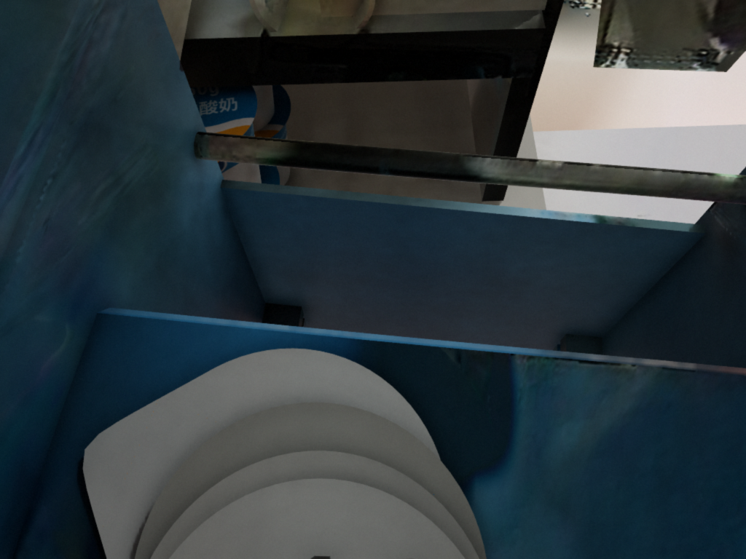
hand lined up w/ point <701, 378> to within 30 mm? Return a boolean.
False
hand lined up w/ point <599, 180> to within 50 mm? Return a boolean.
False
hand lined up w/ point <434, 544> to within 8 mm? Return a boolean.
False
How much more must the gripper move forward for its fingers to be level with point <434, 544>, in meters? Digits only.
0.03
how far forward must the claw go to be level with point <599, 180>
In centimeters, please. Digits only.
14
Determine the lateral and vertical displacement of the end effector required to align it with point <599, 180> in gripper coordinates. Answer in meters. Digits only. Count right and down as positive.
0.08, -0.04
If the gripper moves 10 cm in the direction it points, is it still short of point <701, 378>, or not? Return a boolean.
False
